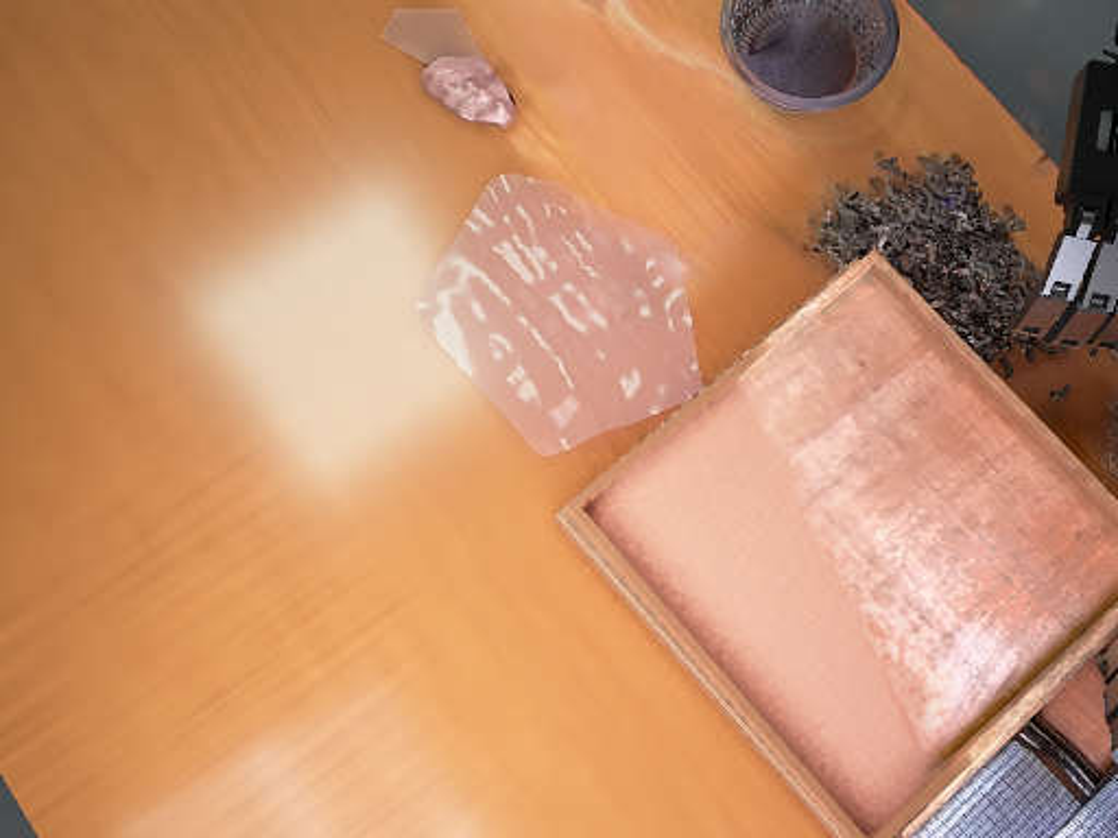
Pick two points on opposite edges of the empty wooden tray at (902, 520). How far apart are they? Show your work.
Real size ≈ 40.5 cm
Opposite edges: (724, 372), (1021, 715)
Size in the image = sqrt((1021 - 724)^2 + (715 - 372)^2) = 454 px
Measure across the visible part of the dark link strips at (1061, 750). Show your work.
Real size ≈ 8.1 cm
Opposite edges: (1028, 721), (1098, 783)
Size in the image = sqrt((1098 - 1028)^2 + (783 - 721)^2) = 94 px
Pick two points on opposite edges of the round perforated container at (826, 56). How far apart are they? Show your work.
Real size ≈ 17.0 cm
Opposite edges: (727, 56), (894, 56)
Size in the image = 894 - 727 = 167 px
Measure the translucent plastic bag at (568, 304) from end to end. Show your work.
Real size ≈ 28.8 cm
Opposite edges: (476, 201), (661, 409)
Size in the image = sqrt((661 - 476)^2 + (409 - 201)^2) = 278 px
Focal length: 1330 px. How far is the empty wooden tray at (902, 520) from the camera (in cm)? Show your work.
Depth = focal length * real size / size in the image = 1330 * 40.5 / 454 = 118.6 cm
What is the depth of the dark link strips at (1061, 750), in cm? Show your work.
Depth = focal length * real size / size in the image = 1330 * 8.1 / 94 = 114.6 cm
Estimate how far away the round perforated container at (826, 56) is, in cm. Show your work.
Depth = focal length * real size / size in the image = 1330 * 17.0 / 167 = 135.4 cm
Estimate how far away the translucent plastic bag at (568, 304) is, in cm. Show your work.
Depth = focal length * real size / size in the image = 1330 * 28.8 / 278 = 137.8 cm
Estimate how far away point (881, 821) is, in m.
1.158
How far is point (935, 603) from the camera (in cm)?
120.9
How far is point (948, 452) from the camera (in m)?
1.246
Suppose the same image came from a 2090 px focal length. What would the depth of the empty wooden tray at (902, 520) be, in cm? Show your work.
Depth = focal length * real size / size in the image = 2090 * 40.5 / 454 = 186.4 cm
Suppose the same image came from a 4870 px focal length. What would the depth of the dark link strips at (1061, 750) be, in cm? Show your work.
Depth = focal length * real size / size in the image = 4870 * 8.1 / 94 = 419.6 cm
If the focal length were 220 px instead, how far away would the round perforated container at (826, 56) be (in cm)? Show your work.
Depth = focal length * real size / size in the image = 220 * 17.0 / 167 = 22.4 cm
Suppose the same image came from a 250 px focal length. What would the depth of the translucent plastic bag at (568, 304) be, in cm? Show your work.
Depth = focal length * real size / size in the image = 250 * 28.8 / 278 = 25.9 cm
